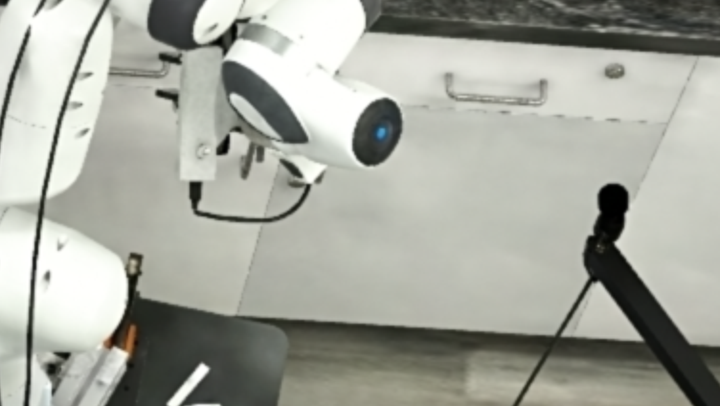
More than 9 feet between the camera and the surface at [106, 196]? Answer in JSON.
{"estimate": true}
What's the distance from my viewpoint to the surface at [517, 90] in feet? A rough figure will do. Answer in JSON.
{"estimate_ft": 15}
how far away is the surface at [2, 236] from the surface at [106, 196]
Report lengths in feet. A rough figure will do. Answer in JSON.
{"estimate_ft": 3}
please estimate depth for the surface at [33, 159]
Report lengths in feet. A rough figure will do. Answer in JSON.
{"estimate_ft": 12}
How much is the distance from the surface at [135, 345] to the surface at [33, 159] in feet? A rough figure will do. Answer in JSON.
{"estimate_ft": 2}
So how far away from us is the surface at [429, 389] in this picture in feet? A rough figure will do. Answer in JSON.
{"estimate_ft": 17}
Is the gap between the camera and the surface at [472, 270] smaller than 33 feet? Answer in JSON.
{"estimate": true}
